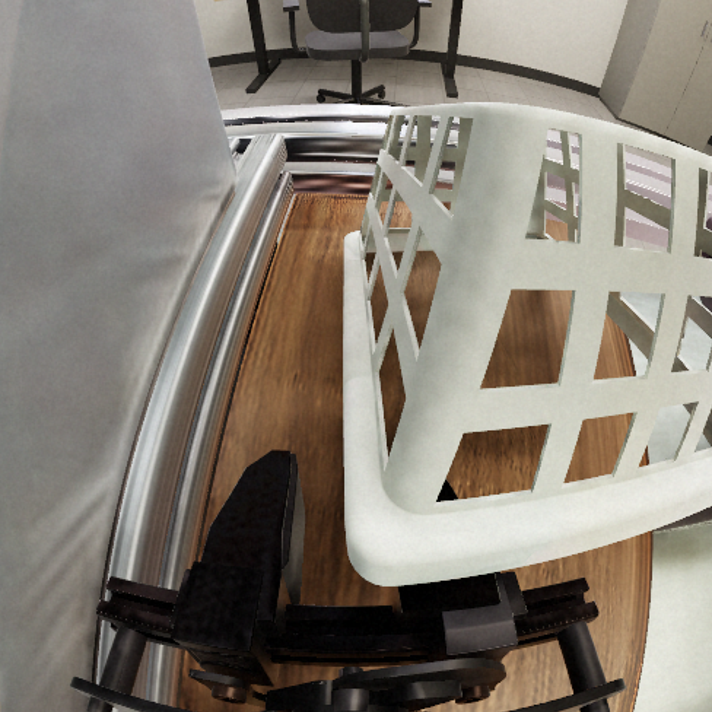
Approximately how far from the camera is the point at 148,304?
9.5cm

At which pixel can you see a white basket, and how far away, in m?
(489, 151), 0.037 m

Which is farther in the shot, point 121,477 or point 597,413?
point 121,477

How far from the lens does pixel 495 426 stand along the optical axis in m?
0.048

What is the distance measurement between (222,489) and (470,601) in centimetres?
9.8

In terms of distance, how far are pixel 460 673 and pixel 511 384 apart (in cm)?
11.6

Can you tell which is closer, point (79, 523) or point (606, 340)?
point (79, 523)

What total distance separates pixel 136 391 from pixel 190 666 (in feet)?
0.316

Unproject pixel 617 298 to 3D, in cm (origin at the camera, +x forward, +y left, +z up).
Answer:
(10.7, -8.7, 1.9)

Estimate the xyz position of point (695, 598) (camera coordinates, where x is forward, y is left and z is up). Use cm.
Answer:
(18.4, -28.3, -20.1)

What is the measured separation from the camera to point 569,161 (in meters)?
0.110

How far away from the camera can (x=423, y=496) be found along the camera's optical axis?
0.052 metres

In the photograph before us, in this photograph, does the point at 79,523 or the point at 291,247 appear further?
the point at 291,247

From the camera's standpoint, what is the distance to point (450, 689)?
0.134 ft

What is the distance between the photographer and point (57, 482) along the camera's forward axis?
0.062m

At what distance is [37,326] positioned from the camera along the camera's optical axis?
56 mm

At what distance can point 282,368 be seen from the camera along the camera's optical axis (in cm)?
14.6

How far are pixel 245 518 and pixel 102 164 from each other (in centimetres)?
8.2
